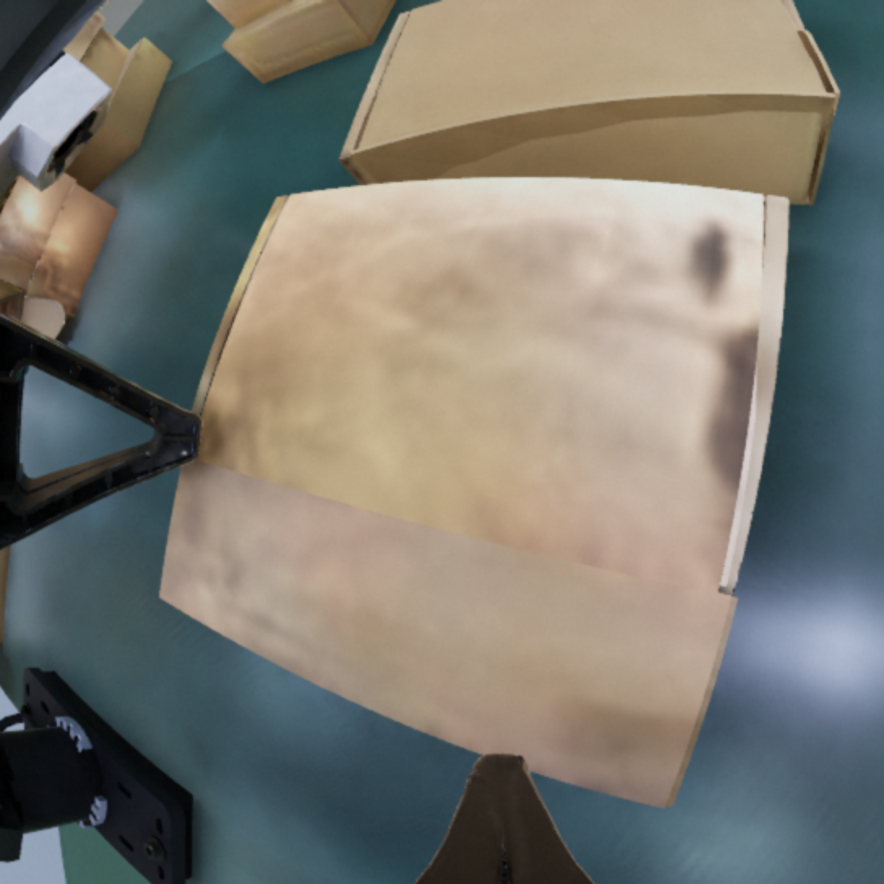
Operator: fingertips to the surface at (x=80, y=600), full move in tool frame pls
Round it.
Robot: 28 cm to the left; 9 cm down; 18 cm forward
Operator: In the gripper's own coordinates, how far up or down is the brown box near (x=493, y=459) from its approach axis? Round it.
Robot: 4 cm up
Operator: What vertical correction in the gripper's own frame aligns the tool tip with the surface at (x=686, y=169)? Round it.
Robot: 14 cm up
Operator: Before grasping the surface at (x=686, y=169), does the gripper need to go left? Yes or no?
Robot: No
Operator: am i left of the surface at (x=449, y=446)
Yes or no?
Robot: No
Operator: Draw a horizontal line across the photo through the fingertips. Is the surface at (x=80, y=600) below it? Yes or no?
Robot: No
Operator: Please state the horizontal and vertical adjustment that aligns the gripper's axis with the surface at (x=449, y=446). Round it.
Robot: 1 cm to the left; 4 cm up
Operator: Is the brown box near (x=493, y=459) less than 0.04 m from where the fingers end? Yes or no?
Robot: No
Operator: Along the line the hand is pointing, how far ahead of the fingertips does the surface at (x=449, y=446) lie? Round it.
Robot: 7 cm
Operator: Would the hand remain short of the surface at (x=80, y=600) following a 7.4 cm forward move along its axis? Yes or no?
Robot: Yes
